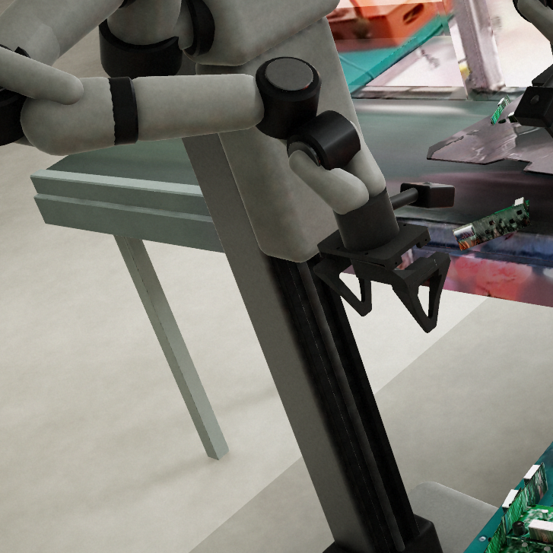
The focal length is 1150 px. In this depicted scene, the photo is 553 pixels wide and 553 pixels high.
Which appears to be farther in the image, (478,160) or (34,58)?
(478,160)

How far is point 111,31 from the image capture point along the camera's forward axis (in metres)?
1.291

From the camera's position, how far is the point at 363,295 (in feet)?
3.995

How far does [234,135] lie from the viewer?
4.647ft

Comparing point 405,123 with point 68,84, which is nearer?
point 68,84

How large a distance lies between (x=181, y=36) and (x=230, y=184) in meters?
0.296

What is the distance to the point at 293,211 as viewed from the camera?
1442mm

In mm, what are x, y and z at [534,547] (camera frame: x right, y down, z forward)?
(249, 261, 1114)

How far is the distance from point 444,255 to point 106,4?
0.420 metres

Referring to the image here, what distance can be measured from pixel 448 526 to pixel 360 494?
301mm

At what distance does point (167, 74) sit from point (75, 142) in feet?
0.961

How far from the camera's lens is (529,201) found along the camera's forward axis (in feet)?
5.376

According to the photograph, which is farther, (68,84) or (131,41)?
(131,41)

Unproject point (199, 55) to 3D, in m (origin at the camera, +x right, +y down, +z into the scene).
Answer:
(-0.090, -0.259, 1.354)

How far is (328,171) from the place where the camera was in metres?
1.099

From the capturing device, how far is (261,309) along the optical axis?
1679 mm

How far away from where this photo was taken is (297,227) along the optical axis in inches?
57.14
